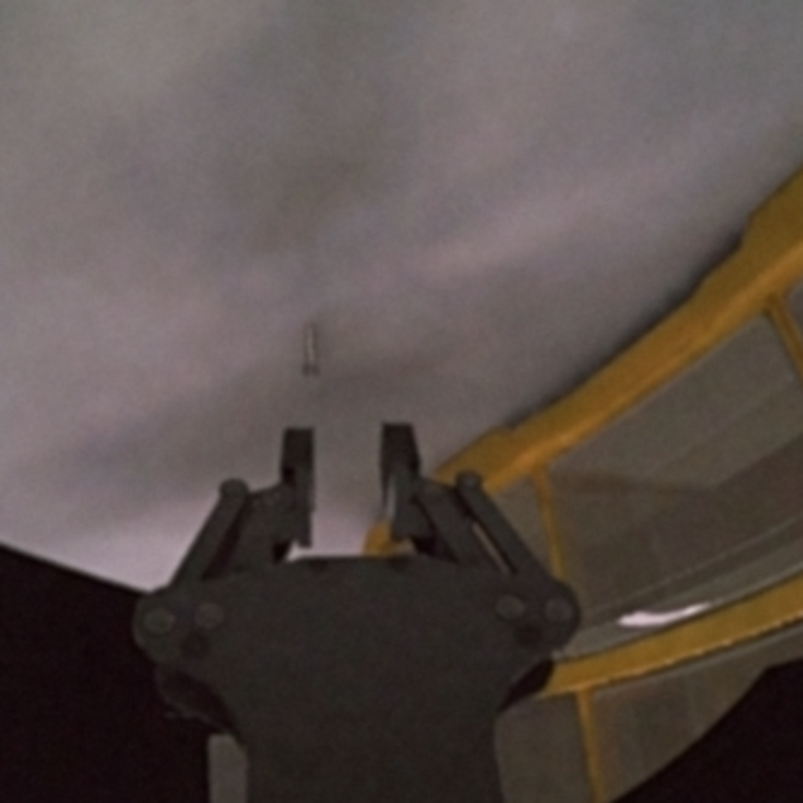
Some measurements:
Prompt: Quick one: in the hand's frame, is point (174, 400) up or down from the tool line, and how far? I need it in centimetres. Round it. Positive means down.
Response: 2

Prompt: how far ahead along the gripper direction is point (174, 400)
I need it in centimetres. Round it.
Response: 5

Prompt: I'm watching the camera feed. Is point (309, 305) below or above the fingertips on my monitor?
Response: above

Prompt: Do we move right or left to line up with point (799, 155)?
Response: right

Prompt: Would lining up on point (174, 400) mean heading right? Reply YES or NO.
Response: NO

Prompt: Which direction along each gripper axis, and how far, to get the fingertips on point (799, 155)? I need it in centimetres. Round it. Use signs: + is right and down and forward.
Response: 14, -9, 1

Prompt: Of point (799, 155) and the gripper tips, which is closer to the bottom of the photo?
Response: the gripper tips

